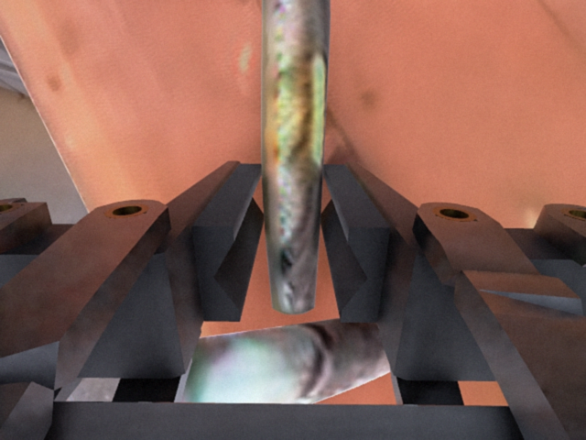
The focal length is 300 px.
**closer to camera: the spot at pixel (186, 166) or the spot at pixel (264, 85)?
[a] the spot at pixel (264, 85)
[b] the spot at pixel (186, 166)**
a

**Could you figure out which of the spot at pixel (85, 423) and the spot at pixel (385, 99) is farther away?
[a] the spot at pixel (385, 99)
[b] the spot at pixel (85, 423)**
a

**What's the distance from my viewpoint to the spot at pixel (25, 20)?
[a] 6 in
[b] 10 in
[c] 2 in
[d] 4 in**
a

**depth of the spot at pixel (421, 20)
No need to be exact.**
6 in.

**Determine the distance from the spot at pixel (85, 423) to the spot at pixel (264, 85). No need to be exact.**
4 in.

**Report the depth value at the spot at pixel (416, 102).
[a] 11 in
[b] 6 in**
b

